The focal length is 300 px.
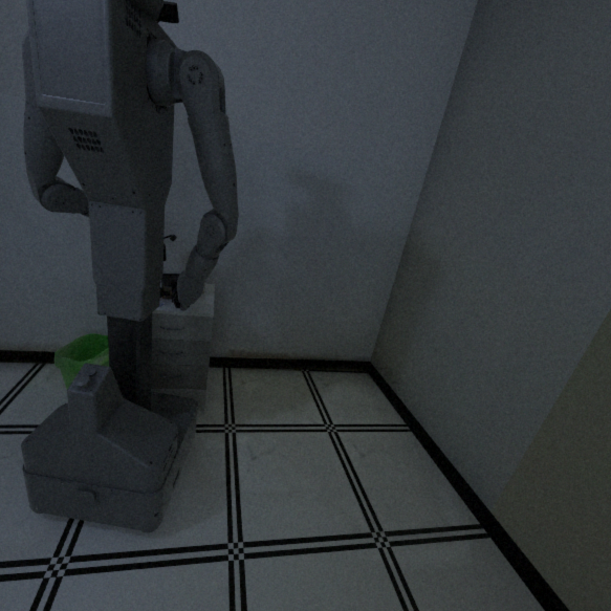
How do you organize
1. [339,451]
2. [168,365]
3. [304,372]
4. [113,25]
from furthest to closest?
[304,372]
[339,451]
[168,365]
[113,25]

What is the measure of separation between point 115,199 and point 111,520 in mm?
1109

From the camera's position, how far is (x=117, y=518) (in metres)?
1.024

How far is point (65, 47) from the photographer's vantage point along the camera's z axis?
577mm

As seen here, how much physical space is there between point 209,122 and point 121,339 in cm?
79.4

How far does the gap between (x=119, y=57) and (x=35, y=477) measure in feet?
4.248

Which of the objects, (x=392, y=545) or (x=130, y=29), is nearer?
(x=130, y=29)

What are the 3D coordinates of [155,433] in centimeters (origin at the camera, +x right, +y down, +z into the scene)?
(-54.6, 46.2, 104.9)

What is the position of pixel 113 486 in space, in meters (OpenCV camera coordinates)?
(-0.655, 0.617, 0.975)

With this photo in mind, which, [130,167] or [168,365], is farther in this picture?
[168,365]

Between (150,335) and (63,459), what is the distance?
0.482 m

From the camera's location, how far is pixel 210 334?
1.513m

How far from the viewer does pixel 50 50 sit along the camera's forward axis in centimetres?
57.7

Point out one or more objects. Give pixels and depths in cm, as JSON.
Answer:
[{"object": "chest drawer", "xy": [180, 348], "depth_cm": 149.9}]

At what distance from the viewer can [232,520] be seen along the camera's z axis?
4.046 feet

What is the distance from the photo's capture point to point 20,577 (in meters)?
0.894

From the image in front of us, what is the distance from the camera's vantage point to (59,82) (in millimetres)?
599

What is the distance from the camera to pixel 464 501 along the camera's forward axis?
1.604 m
